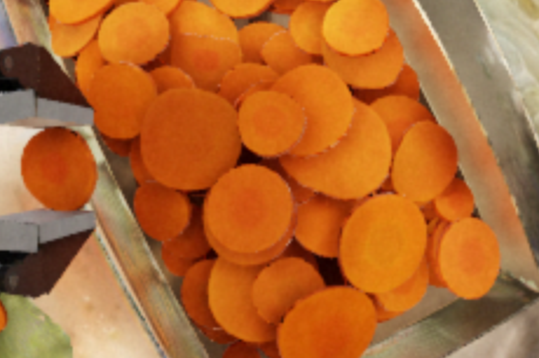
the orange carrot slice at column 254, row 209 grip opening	38 mm.
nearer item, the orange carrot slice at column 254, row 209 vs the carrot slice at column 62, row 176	The carrot slice.
